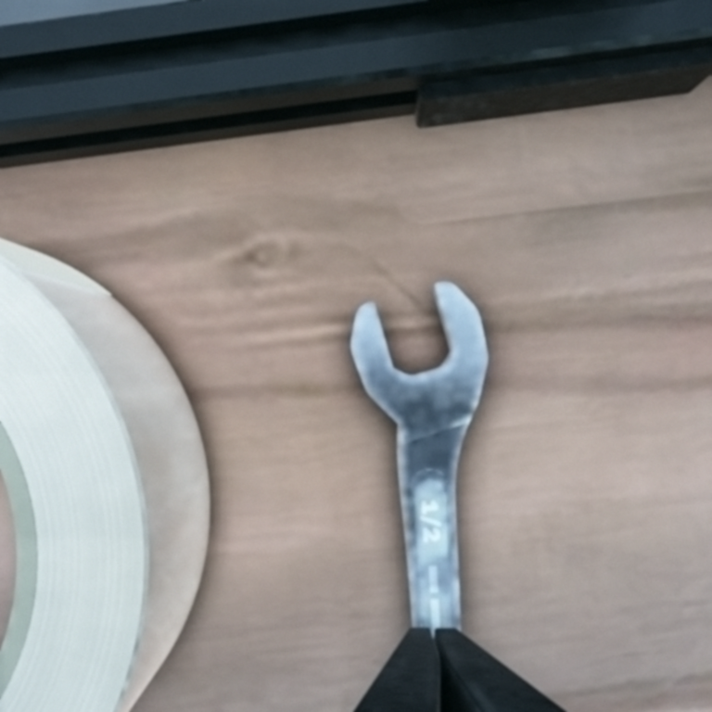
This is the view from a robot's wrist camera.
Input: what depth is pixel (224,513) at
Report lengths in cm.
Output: About 13.0 cm
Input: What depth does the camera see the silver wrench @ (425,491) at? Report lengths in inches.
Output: About 4.8 in
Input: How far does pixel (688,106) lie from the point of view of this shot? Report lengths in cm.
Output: About 13.0 cm
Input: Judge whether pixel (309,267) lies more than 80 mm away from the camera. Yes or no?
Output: Yes
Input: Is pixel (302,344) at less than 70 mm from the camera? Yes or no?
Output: No
